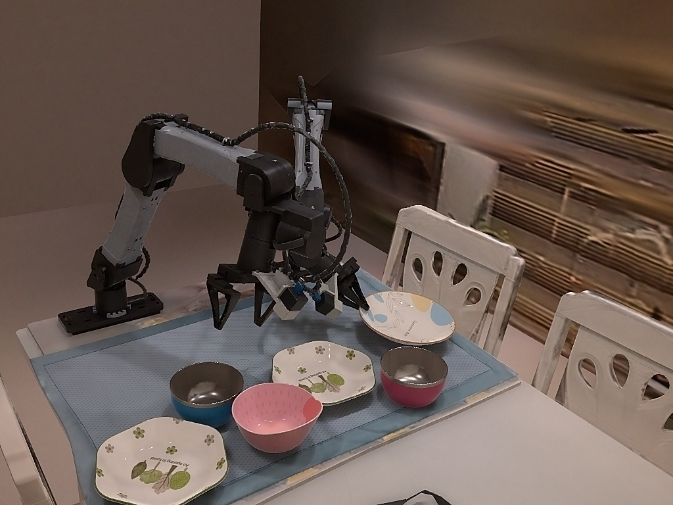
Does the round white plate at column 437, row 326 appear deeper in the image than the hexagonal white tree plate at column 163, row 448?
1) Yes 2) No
1) Yes

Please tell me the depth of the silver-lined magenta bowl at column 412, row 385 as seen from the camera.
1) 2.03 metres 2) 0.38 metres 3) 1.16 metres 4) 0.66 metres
3) 1.16 metres

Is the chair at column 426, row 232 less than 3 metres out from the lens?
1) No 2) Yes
2) Yes

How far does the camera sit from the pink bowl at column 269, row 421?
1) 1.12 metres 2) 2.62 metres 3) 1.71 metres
1) 1.12 metres

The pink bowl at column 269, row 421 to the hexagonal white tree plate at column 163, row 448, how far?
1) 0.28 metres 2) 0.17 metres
2) 0.17 metres

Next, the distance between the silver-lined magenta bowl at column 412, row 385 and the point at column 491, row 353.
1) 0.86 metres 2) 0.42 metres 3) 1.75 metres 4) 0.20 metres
2) 0.42 metres

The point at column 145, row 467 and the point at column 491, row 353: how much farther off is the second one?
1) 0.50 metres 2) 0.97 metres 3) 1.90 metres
1) 0.50 metres

